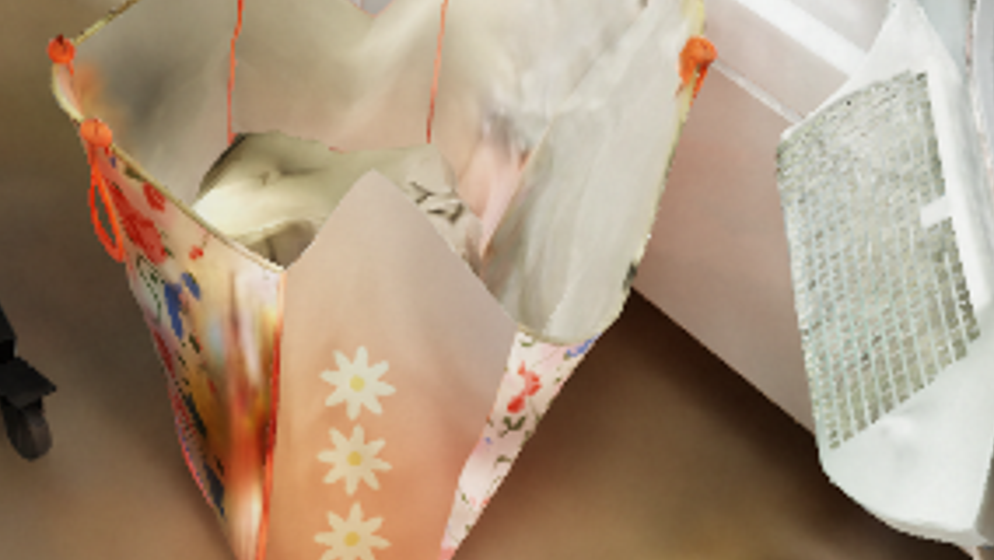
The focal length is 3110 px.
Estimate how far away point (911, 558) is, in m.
2.410
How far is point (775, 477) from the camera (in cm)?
248.7
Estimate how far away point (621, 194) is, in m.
2.329
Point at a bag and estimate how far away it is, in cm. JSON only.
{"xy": [341, 372], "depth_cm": 233.5}
